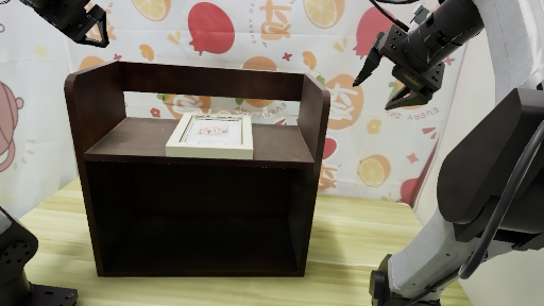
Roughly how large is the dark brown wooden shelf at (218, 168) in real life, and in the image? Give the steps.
True size ≈ 40.4 cm
Endpoints: (77, 168), (320, 168)
Apparent size = 320 - 77 = 243 px
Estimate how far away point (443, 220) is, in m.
0.299
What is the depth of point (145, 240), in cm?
68.8
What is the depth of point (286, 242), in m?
0.719
